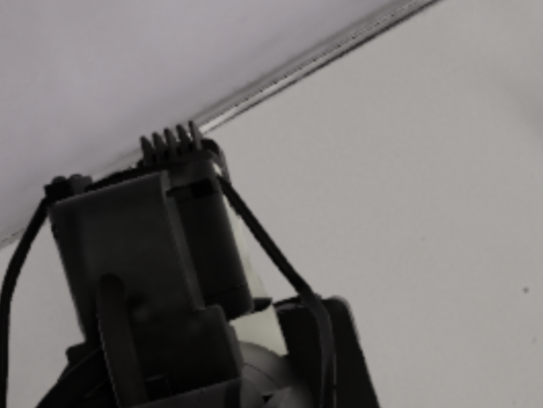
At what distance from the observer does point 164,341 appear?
0.551 meters

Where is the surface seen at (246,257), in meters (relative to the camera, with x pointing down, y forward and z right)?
(0.020, 0.666, -0.009)

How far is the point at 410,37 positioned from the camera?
1.219 metres

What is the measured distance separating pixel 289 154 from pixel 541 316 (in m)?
0.210

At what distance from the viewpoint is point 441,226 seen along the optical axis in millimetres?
1144

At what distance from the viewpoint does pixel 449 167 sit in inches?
45.80

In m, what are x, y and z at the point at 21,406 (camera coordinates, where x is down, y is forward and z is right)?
(0.131, 1.164, -0.162)

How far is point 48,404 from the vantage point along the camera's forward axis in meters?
0.544

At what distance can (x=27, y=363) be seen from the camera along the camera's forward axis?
1.178 m

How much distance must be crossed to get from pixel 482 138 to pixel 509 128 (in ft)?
0.059

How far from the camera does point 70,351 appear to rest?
556 millimetres

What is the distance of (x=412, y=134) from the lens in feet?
3.879

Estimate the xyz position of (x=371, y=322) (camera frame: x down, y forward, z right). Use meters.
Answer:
(0.074, 1.125, 0.063)

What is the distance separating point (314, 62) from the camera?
4.138 ft
